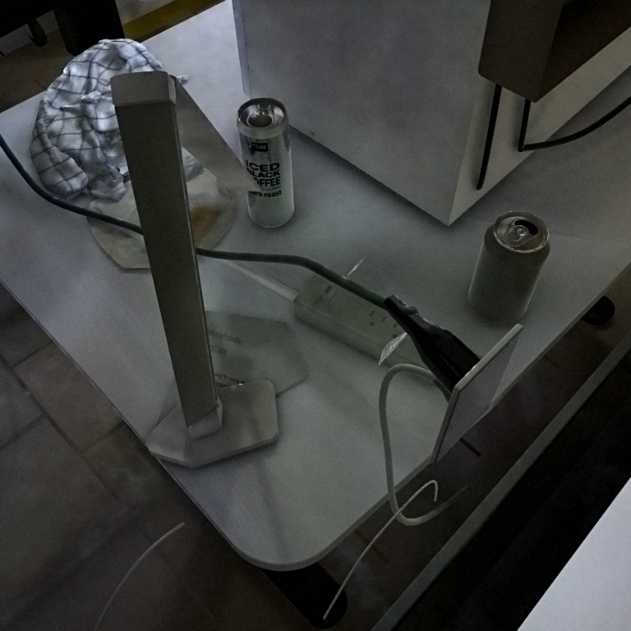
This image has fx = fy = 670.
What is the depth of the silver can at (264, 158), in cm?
80.9
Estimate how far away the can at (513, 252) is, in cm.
73.4
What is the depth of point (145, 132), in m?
0.41
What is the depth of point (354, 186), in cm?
87.9
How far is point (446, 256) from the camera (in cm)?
80.6
